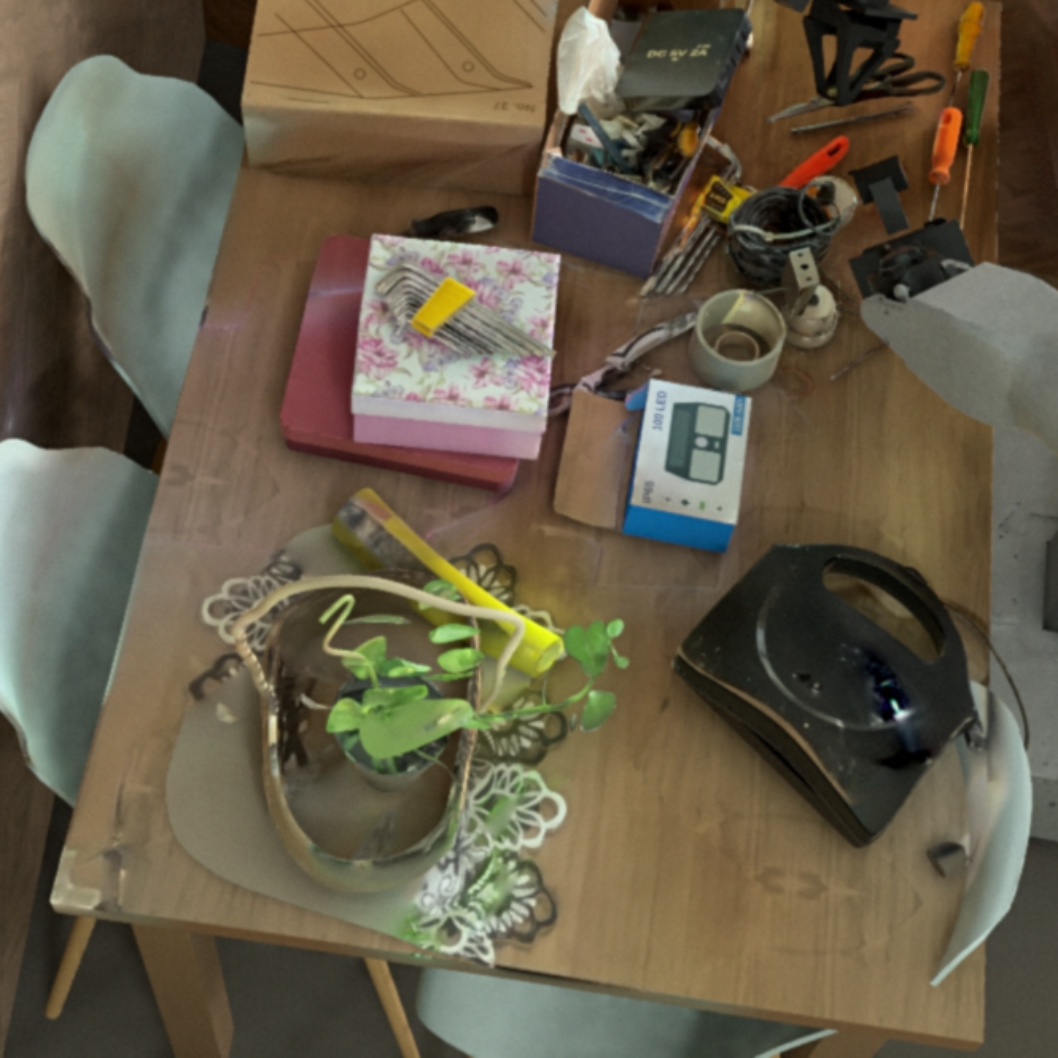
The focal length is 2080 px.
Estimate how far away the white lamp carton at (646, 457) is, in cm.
201.1
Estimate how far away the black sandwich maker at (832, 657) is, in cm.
181.7
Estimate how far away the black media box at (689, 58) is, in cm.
220.6
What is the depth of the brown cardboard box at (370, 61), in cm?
207.3
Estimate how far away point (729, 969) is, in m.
1.767
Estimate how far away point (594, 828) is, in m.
1.824
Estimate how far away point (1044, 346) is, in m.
1.593
